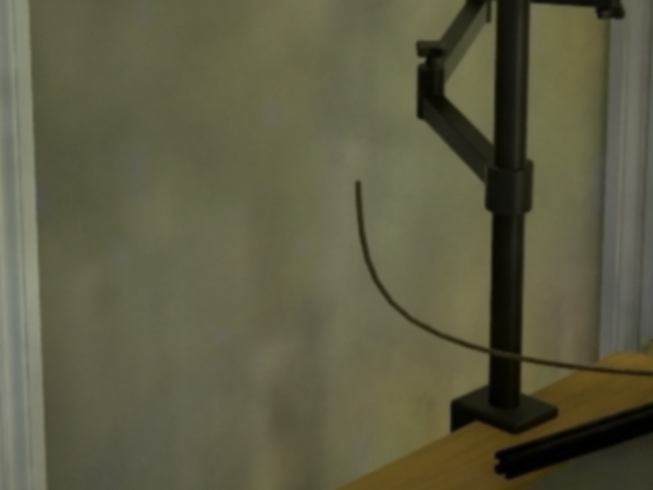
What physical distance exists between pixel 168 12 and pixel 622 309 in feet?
2.98

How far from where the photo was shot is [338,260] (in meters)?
3.45

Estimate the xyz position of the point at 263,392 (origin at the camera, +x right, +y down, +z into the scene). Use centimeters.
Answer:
(-7.1, 16.8, 341.8)

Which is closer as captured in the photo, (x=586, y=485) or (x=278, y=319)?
(x=586, y=485)

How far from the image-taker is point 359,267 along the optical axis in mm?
3482

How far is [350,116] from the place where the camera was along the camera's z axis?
340.3cm

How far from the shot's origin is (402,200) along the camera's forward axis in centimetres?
350.6

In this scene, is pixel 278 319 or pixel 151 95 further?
pixel 278 319

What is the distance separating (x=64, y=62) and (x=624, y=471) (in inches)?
31.78

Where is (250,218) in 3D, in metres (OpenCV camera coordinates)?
(-0.084, -0.030, 3.328)

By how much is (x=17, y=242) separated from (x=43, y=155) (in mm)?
93

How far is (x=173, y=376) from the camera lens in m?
3.31

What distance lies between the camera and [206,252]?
329.1 centimetres

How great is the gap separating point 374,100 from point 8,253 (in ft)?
1.80

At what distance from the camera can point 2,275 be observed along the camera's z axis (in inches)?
120.94

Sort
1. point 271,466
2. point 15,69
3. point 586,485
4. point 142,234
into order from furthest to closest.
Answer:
point 271,466
point 142,234
point 15,69
point 586,485

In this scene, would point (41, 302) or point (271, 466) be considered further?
point (271, 466)

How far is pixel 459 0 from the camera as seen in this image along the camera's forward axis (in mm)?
3488

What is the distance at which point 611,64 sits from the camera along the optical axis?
12.192 ft

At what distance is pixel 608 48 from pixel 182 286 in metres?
0.72

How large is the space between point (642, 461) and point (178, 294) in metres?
0.81

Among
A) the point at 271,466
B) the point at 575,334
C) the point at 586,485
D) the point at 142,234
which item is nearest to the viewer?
the point at 586,485

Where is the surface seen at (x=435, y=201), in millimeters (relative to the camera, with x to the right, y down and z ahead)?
(128, -51, 3549)
